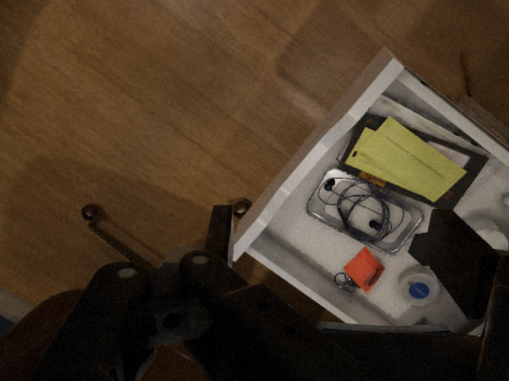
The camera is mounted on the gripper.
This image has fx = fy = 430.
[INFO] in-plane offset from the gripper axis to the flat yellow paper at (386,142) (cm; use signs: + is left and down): (-14.6, 7.1)
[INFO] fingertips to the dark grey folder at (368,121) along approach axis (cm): 39.4
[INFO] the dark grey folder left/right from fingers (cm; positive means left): -12.4
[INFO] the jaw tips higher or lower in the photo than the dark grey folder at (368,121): lower
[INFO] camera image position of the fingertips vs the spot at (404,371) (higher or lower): higher
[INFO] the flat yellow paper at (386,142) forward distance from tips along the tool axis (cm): 38.0
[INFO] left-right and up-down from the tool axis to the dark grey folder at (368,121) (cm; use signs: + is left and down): (-12.4, 4.7)
